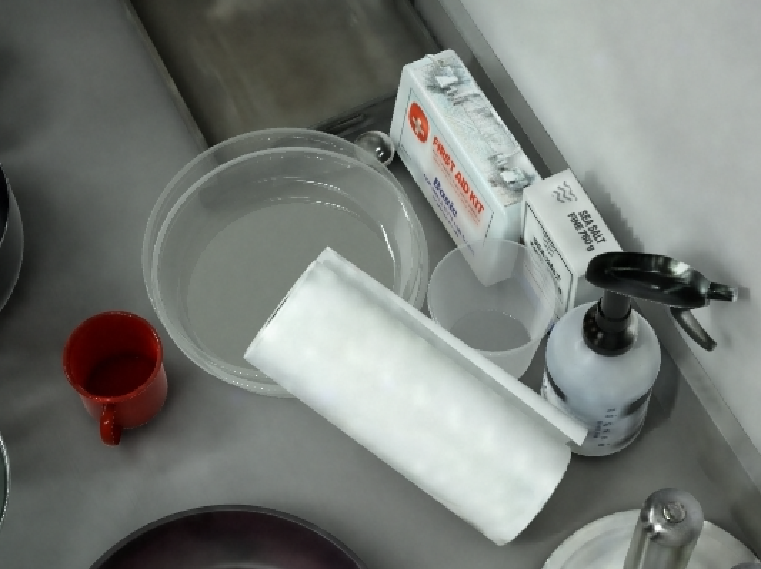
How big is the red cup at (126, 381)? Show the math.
Real size: about 11.0 cm
Opposite edges: (91, 318), (148, 420)
Apparent size = sqrt((148 - 91)^2 + (420 - 318)^2) = 117 px
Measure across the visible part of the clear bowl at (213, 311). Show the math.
Real size: about 26.1 cm
Opposite edges: (157, 316), (392, 174)
Apparent size = sqrt((392 - 157)^2 + (316 - 174)^2) = 275 px
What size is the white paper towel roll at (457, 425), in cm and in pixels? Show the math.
Real size: about 28.4 cm
Opposite edges: (284, 298), (552, 494)
Apparent size = sqrt((552 - 284)^2 + (494 - 298)^2) = 332 px
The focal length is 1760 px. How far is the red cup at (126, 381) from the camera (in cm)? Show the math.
Distance from the camera = focal length * real size / apparent size = 1760 * 11.0 / 117 = 165.5 cm
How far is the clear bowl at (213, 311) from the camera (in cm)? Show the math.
Distance from the camera = focal length * real size / apparent size = 1760 * 26.1 / 275 = 167.0 cm
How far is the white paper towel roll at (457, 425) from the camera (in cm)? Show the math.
Distance from the camera = focal length * real size / apparent size = 1760 * 28.4 / 332 = 150.6 cm
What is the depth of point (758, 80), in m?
1.212
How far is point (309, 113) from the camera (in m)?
1.796
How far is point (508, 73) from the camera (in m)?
1.701
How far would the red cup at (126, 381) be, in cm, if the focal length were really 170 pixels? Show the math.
Distance from the camera = focal length * real size / apparent size = 170 * 11.0 / 117 = 16.0 cm
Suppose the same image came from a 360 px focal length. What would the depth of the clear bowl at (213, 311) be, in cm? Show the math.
Distance from the camera = focal length * real size / apparent size = 360 * 26.1 / 275 = 34.2 cm
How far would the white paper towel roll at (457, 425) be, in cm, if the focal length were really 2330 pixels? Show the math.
Distance from the camera = focal length * real size / apparent size = 2330 * 28.4 / 332 = 199.3 cm
